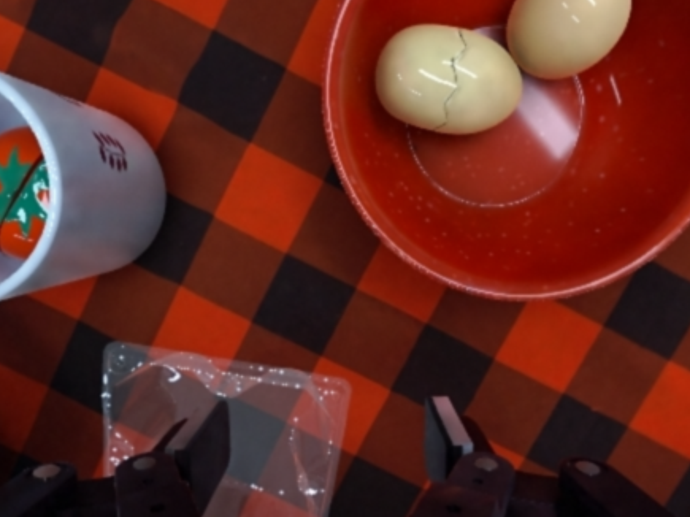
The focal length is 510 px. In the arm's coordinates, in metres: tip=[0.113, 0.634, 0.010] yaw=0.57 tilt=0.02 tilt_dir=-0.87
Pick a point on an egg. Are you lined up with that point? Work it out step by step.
Egg: at (498, 92)
Going straight down, the gripper lands at: (337, 333)
Offset right in the picture ~ 0.068 m
Offset up in the picture ~ 0.113 m
Picture right, in the arm's axes = (cos(yaw), sin(yaw)) = (cos(0.57), sin(0.57)) = (0.842, 0.540)
Picture up, in the arm's axes = (-sin(yaw), cos(yaw)) = (-0.540, 0.842)
Move = offset right * picture right + offset up * picture up = 0.068 * (0.842, 0.540) + 0.113 * (-0.540, 0.842) = (-0.004, 0.132) m
Goal = tip + move = (0.113, 0.634) + (-0.004, 0.132) = (0.109, 0.766) m
Length of the move = sqrt((-0.004)**2 + 0.132**2) = 0.132 m
Lined up (within 0.02 m)? 0.132 >= 0.02, so no
